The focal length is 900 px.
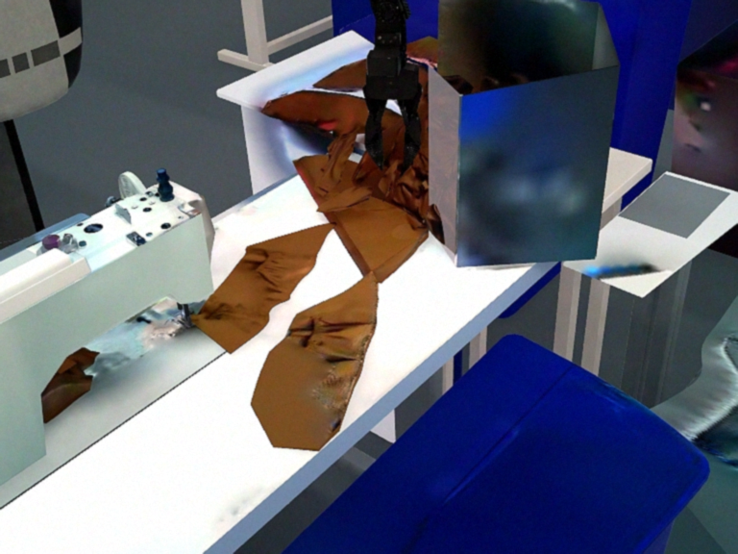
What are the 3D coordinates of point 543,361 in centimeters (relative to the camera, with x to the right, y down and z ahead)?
(26.0, 12.5, 133.7)

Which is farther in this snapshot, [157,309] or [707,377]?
[707,377]

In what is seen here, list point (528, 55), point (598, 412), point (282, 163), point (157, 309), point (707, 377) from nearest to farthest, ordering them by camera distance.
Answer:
point (598, 412)
point (157, 309)
point (707, 377)
point (528, 55)
point (282, 163)

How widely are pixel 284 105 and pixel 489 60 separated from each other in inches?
15.75

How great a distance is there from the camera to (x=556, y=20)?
5.024ft

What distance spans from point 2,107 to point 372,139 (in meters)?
0.563

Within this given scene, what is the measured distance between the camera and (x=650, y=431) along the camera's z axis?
120.8 centimetres

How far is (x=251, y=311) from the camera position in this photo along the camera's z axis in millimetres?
1309

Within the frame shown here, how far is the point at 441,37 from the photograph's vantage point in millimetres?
1627

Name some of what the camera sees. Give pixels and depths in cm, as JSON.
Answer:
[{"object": "folded board screen", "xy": [519, 194], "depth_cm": 130.2}, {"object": "dark sewing machine knob", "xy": [164, 191], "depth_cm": 115.1}, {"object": "flat brown fabric panel", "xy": [378, 217], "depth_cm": 149.4}]

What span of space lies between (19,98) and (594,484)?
933 millimetres

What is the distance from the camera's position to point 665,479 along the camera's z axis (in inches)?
44.79

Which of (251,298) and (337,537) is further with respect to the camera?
(251,298)

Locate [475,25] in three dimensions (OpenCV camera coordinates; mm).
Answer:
(193, -456, 1628)

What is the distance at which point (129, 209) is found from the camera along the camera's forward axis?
1149 mm

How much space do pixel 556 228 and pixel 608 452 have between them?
1.136 ft

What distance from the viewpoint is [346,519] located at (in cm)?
110.9

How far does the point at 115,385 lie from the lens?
1192 millimetres
